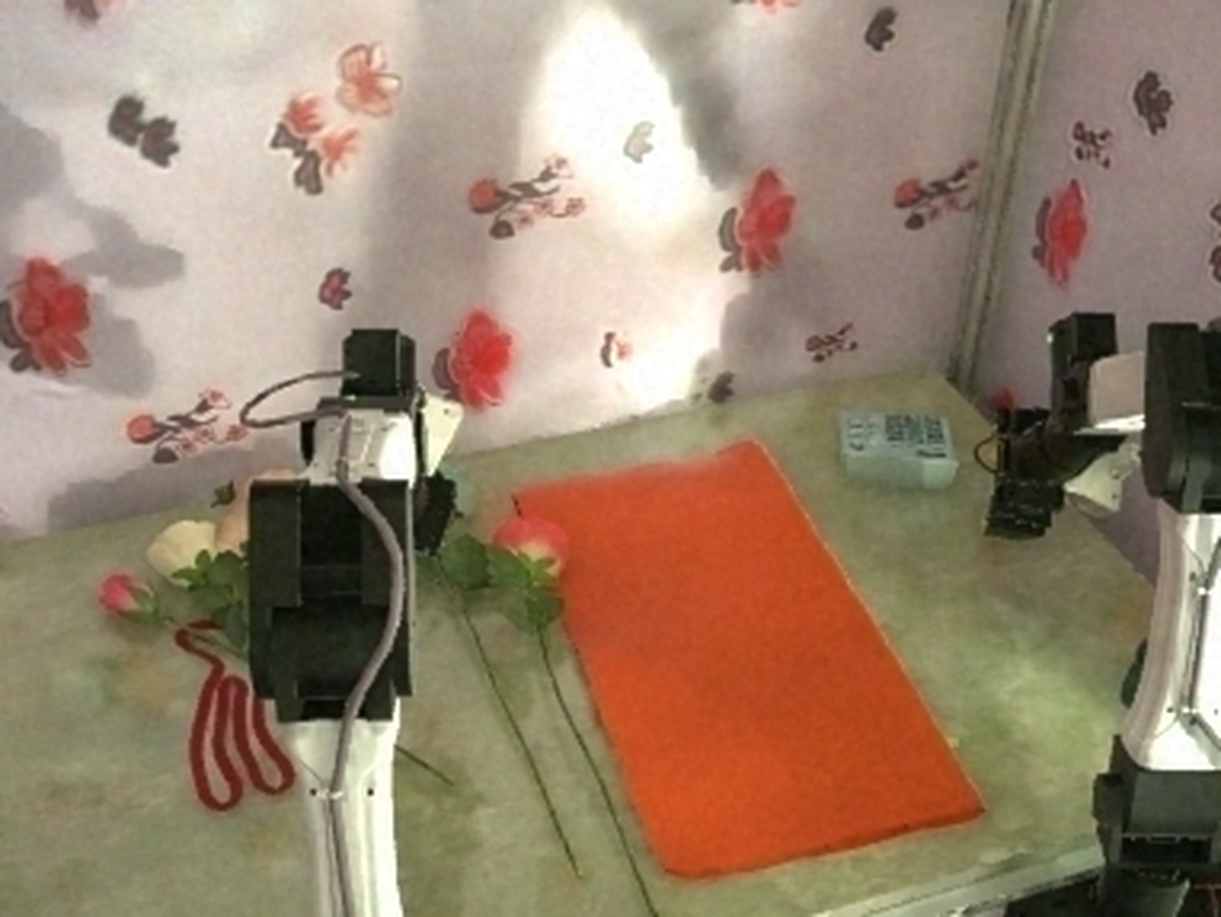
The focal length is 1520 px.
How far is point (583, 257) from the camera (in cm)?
156.9
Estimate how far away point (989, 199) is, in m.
1.69
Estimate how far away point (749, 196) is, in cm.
159.4
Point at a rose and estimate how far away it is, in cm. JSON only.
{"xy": [193, 544], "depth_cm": 145.5}
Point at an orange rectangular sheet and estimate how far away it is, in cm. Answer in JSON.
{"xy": [679, 650], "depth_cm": 141.5}
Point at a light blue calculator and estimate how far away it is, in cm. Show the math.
Location: (931, 461)
Endpoints: (840, 450), (952, 450)
Apparent size = 952 - 840 = 112 px
Actual size: about 12.5 cm
Depth = focal length * actual size / apparent size = 1520 * 12.5 / 112 = 169.6 cm
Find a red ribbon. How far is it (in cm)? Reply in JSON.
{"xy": [241, 723], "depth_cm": 134.2}
